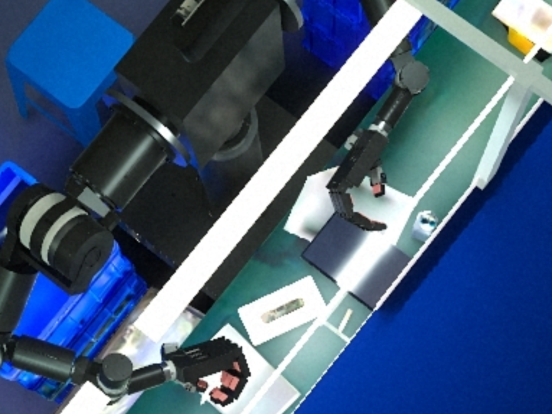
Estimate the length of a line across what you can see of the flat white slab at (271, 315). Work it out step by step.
Real size ≈ 19.7 cm
Opposite edges: (246, 327), (319, 293)
Size in the image = sqrt((319 - 246)^2 + (327 - 293)^2) = 81 px
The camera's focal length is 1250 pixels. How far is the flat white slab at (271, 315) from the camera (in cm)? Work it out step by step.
Distance = focal length * real size / size in the image = 1250 * 19.7 / 81 = 304.0 cm
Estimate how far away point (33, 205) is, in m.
2.431
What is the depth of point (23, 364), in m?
2.687
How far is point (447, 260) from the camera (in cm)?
267.1
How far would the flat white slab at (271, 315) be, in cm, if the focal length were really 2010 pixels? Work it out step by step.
Distance = focal length * real size / size in the image = 2010 * 19.7 / 81 = 488.9 cm
